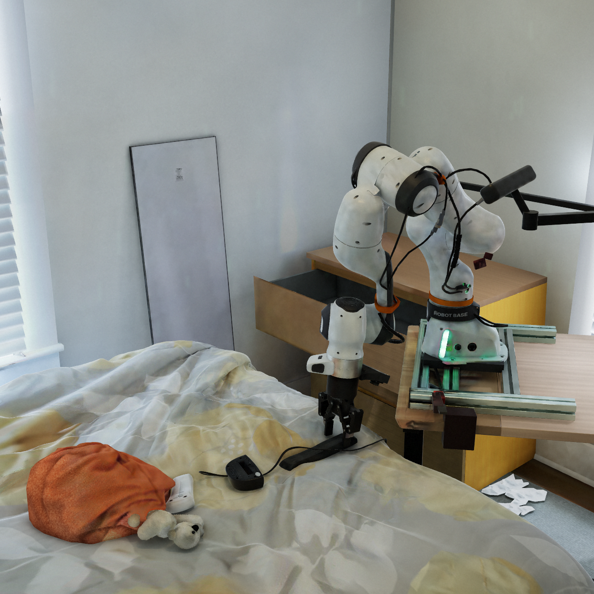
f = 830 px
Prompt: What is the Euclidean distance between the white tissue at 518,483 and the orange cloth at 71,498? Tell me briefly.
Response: About 1.90 m apart.

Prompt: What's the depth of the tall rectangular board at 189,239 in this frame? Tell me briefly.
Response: Somewhere near 2.99 m.

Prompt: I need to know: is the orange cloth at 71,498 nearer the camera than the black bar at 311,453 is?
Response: yep

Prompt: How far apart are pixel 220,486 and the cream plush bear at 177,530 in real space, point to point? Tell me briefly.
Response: Roughly 0.25 m.

